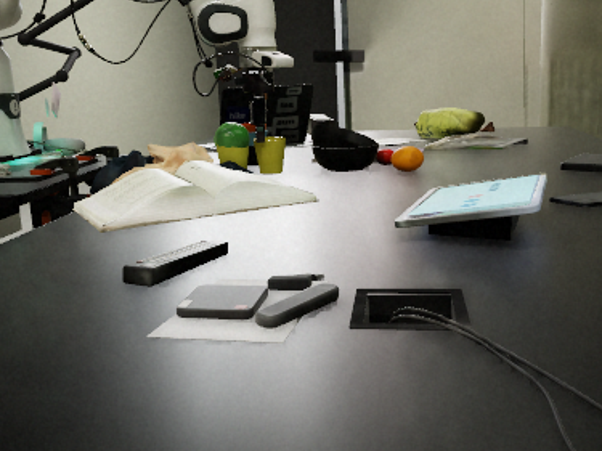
Figure out the depth difference between the tablet located at (474, 211) and the closer white paper located at (198, 326)
I need it in feet. Leave out the unit.
0.8
Between point (40, 235) and the black bowl located at (342, 159), which is further from where the shot was taken?
black bowl located at (342, 159)
Does point (148, 402) fall at a range of less than 4 feet from the camera? True or false?
true
Does the yellow cup located at (272, 162) lie beyond 3.6 feet of the camera? True or false?
true
What's the extra depth of point (514, 161) beyond the open white book located at (140, 190)? I need it in feet. Leave out the unit.
1.6
How much more distant from the viewpoint is point (540, 230) than point (36, 416)? I need it in feet. Leave out the unit.
1.6
Give me the range from the camera to point (506, 130). I need it in feet. Leave out the unit.
8.3
